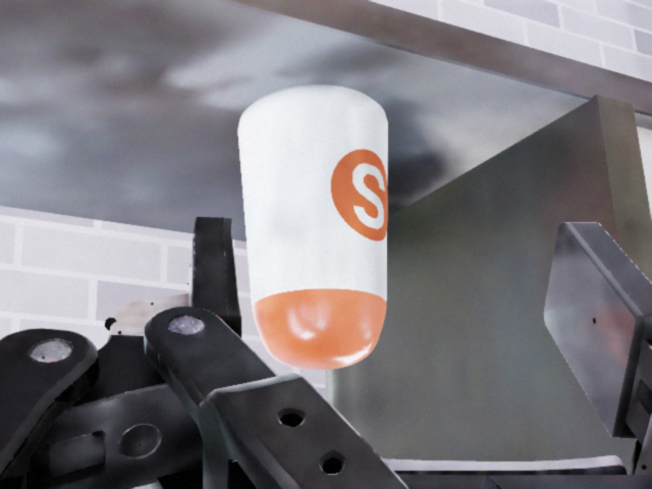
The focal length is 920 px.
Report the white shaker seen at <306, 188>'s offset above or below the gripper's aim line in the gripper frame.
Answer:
0.004 metres up
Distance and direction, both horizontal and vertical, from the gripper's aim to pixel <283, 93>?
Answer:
0.018 metres to the left / 0.021 metres up
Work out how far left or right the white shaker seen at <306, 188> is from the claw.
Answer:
0.014 metres to the left
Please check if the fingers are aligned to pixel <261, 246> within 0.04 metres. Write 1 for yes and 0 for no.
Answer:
1
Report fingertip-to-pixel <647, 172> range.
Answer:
about 0.084 metres
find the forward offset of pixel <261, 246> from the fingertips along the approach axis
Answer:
about 0.021 metres
